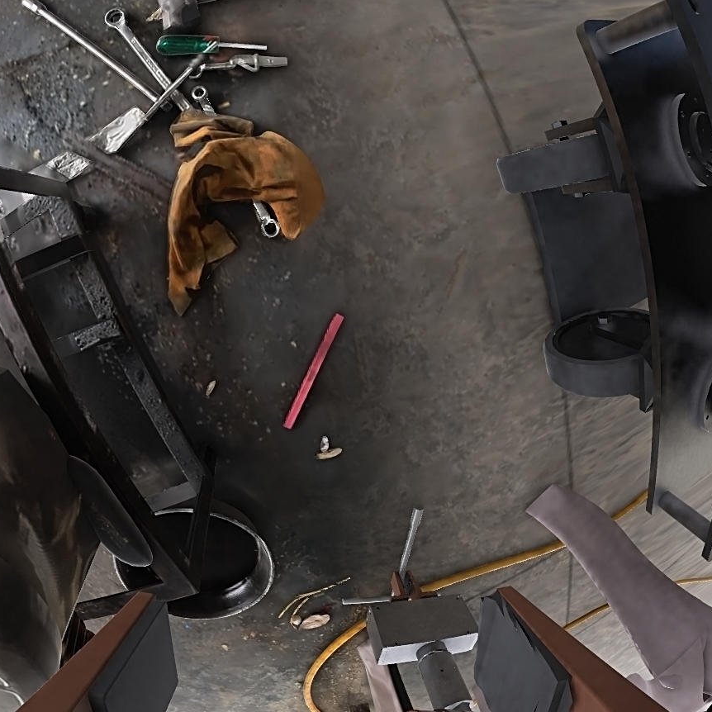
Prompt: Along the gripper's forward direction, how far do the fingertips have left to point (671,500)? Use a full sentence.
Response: Only counting the approach direction, point (671,500) is forward of the fingertip plane by 227 mm.

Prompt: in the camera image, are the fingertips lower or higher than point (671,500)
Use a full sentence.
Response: The fingertips are lower in the camera image.

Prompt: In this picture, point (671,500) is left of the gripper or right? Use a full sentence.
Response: To line up with point (671,500), the gripper must shift right.

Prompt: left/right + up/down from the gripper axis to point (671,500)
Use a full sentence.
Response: The sideways and vertical offset from the gripper's axis to point (671,500) is 366 mm right and 69 mm down.

